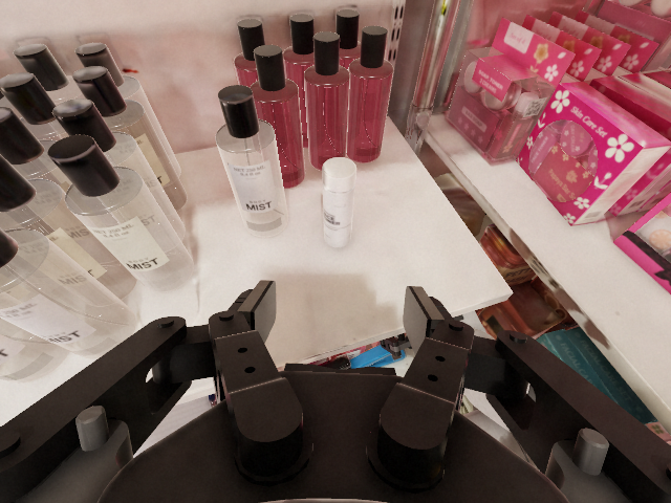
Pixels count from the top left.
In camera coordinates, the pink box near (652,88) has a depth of 37.5 cm.
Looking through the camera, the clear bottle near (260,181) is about 29.8 cm away.
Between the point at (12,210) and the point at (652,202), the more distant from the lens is the point at (652,202).
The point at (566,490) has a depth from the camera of 6.1 cm.
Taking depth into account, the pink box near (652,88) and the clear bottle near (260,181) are 48.1 cm apart.
